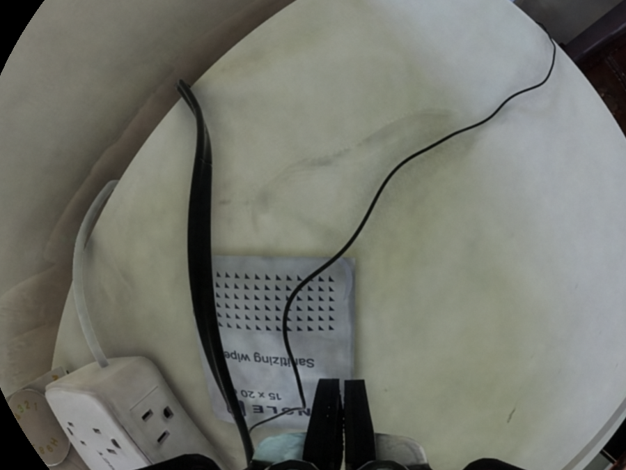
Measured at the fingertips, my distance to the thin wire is 9 cm.
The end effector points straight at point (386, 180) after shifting 1 cm right and 8 cm up.
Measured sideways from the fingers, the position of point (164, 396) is 9 cm left.
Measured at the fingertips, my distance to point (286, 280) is 5 cm.
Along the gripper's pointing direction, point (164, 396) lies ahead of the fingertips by 1 cm.
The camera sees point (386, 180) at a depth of 8 cm.
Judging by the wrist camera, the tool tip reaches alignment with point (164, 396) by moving down.
